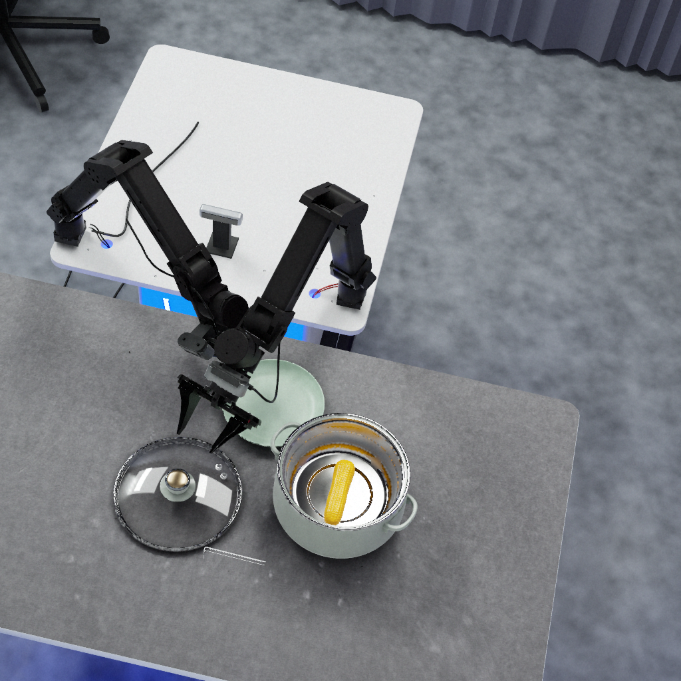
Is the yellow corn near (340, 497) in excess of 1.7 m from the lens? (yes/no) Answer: yes
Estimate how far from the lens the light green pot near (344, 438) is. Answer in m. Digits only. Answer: 2.27
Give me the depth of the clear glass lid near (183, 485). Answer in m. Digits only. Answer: 2.20
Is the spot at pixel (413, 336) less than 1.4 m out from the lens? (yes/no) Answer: no
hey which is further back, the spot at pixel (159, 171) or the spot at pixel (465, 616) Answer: spot at pixel (159, 171)
